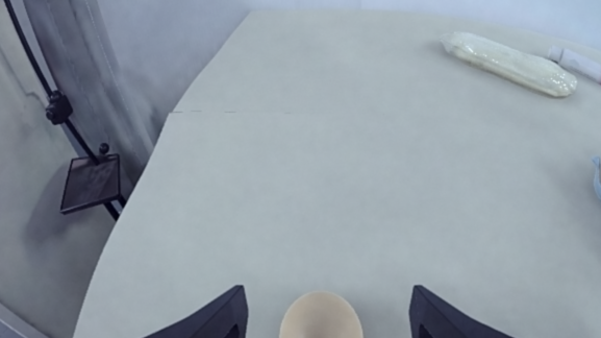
Q1. How should I move — left/right, up/down — so the gripper aims at the brown egg at <320, 320>, in mm?
A1. left 4; down 24

Q2. How much farther forward along the tool axis is the spot at pixel <525, 238> than the fingertips, in mm? Leave out the unit.
A2. 90

Q3. Looking at the gripper, is the spot at pixel <525, 238> off to its left or its right?
A3. right

